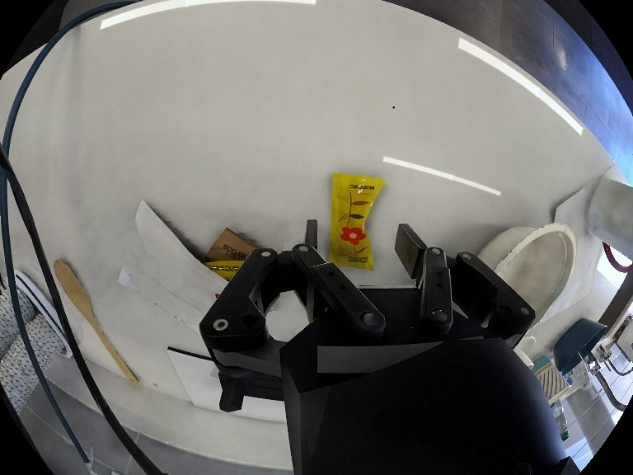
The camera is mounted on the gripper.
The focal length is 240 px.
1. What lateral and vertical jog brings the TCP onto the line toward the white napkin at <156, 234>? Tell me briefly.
Move 16.9 cm to the left and 0.7 cm down.
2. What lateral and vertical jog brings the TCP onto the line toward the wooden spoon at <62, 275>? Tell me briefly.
Move 39.7 cm to the left and 7.2 cm down.
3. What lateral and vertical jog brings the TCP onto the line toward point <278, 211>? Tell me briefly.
Move 5.8 cm to the left and 0.8 cm up.
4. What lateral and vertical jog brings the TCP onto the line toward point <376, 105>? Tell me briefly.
Move 1.3 cm to the right and 8.7 cm up.
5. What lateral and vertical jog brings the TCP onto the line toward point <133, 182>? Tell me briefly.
Move 18.9 cm to the left and 4.0 cm up.
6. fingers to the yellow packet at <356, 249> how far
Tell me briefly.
About 2.0 cm from the yellow packet at <356, 249>.
